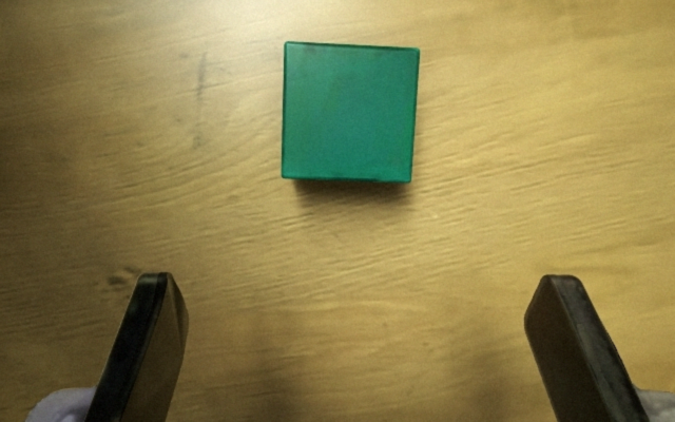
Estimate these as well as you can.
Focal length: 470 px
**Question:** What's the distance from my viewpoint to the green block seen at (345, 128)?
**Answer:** 0.176 m

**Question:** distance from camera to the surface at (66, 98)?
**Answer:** 0.217 m

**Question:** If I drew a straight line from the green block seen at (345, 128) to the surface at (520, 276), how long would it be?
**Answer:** 0.132 m

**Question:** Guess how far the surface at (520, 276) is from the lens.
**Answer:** 0.244 m

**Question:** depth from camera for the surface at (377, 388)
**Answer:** 0.251 m

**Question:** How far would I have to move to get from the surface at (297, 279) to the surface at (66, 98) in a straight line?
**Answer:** 0.137 m

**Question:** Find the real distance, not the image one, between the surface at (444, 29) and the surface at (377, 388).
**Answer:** 0.185 m

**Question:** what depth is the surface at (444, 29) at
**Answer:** 0.221 m

